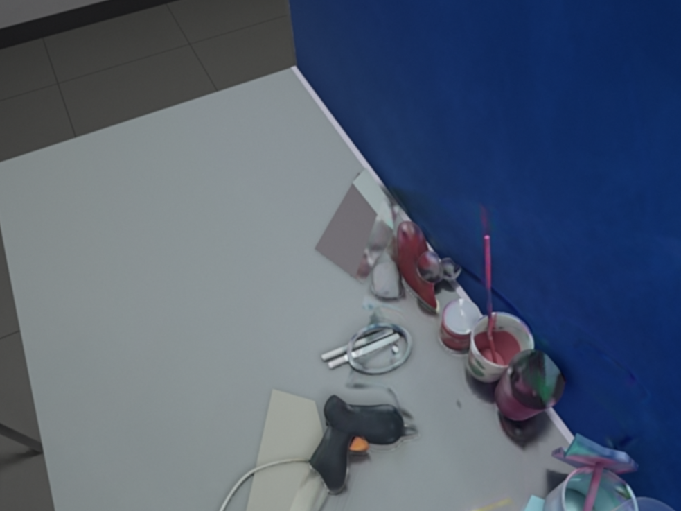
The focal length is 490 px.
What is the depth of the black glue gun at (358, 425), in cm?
58.5
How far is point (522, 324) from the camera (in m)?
0.59
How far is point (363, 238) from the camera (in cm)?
76.0
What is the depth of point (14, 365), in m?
1.47
